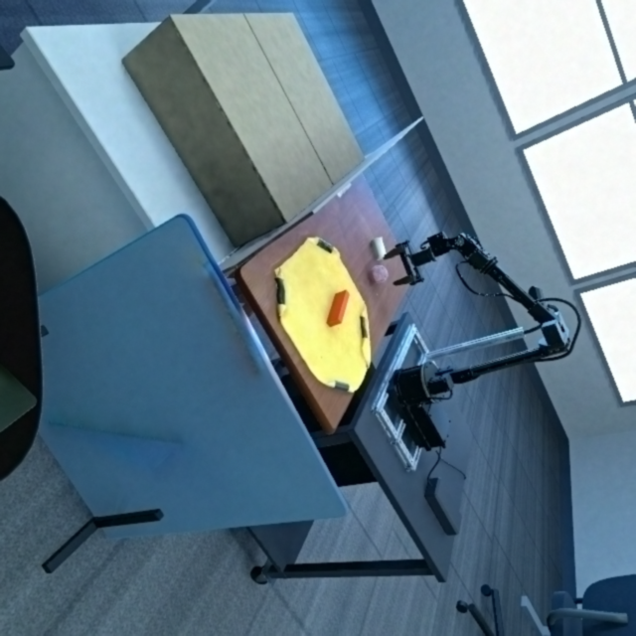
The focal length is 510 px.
Question: Along the viewing direction, how far away is the orange block at (337, 302)?
Answer: 101.5 centimeters

Question: point (289, 393) further than 400 centimeters from cam
Yes or no?
Answer: No

Question: How much distance lies between the shipping box at (236, 84) and the yellow cloth at (311, 296), point to point?
Answer: 40.6 centimeters

Question: What's the distance to the yellow cloth at (311, 296) from the camera position?
Answer: 97.2 centimeters

Question: Please report how much more distance separates the camera from point (19, 476) than from the cardboard panel at (250, 249).
Answer: 22.4 centimeters

Question: How far back from the lens is point (189, 194)?
Answer: 94.7 centimeters

Question: Relative to the shipping box at (236, 84), how far back does point (446, 505) sit?
Answer: 32.9 centimeters

Question: What's the distance to point (308, 52) from the camera position?
Answer: 123.4 centimeters

